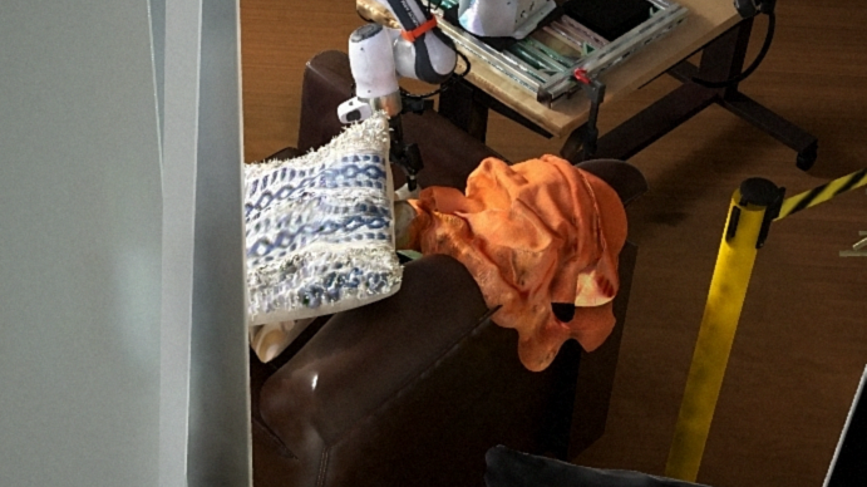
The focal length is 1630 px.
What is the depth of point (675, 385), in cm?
384.1
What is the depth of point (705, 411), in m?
3.115
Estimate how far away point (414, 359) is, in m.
2.771
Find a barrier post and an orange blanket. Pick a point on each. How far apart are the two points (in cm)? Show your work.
Barrier post: pixel (727, 303), depth ≈ 291.1 cm
Orange blanket: pixel (543, 229), depth ≈ 289.5 cm
Difference across the image ≈ 35.4 cm
Depth difference = 291.1 − 289.5 = 1.6 cm
Total distance = √(difference across the image² + depth difference²) = √(35.4² + 1.6²) = 35.4 cm
